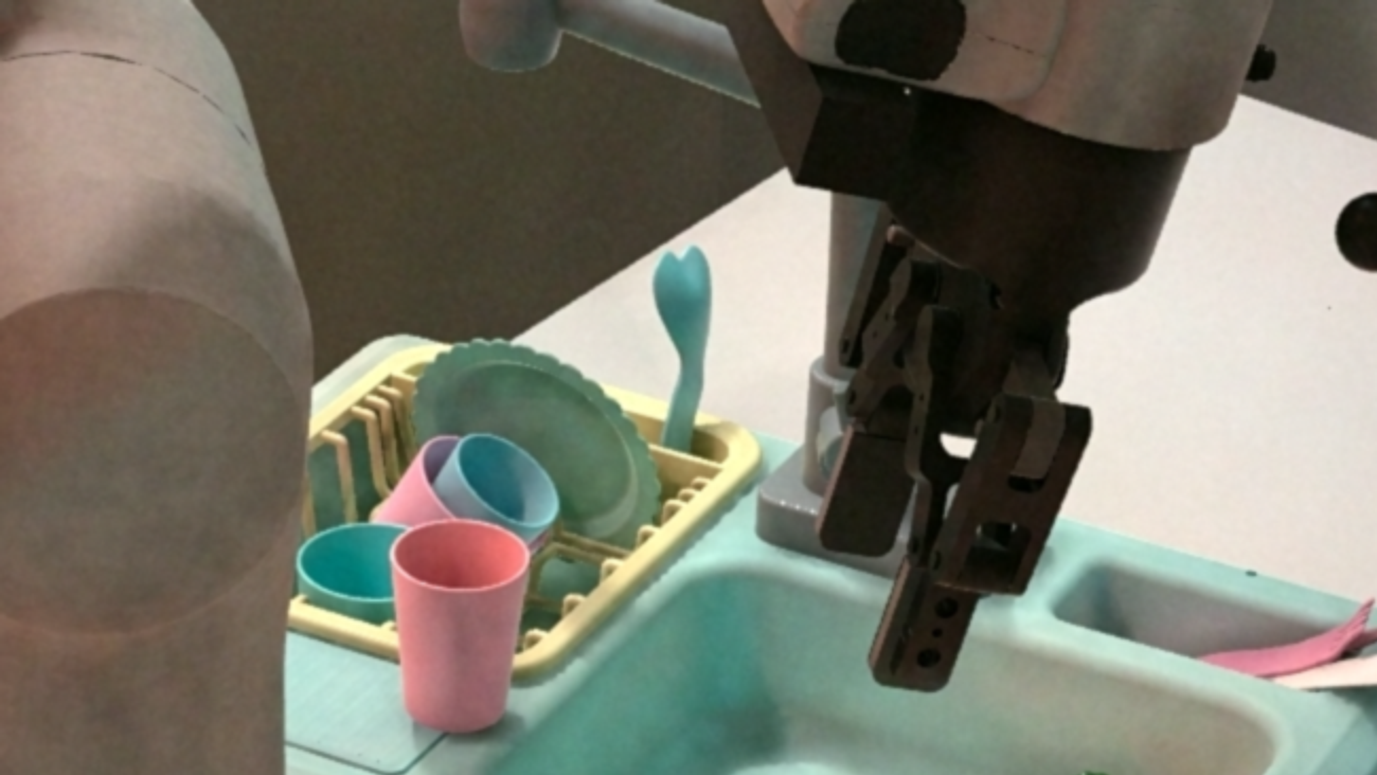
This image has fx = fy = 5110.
Ignore everything else; how wide is the pink cup near (467, 674)? Use a full sentence. The real-world width of the pink cup near (467, 674) is close to 4 cm.
Longest side of the pink cup near (467, 674) — how long? Use a full sentence. Based on the photo, the length of the pink cup near (467, 674) is estimated at 6 cm.
